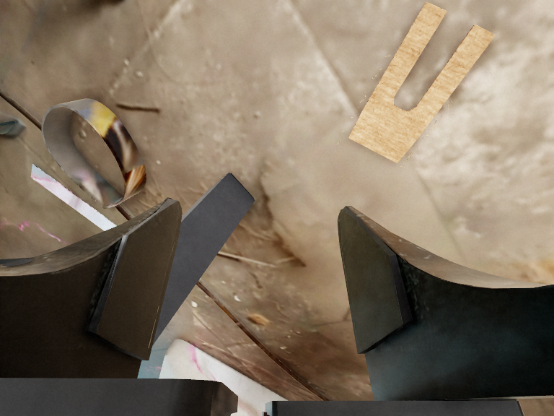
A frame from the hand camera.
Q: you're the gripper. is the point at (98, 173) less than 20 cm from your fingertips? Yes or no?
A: No
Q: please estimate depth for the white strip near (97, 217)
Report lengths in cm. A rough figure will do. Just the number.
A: 46
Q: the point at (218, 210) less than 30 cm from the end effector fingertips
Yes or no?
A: Yes
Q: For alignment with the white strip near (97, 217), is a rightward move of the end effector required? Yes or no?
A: No
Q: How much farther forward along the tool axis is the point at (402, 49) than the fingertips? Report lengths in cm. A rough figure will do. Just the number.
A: 13
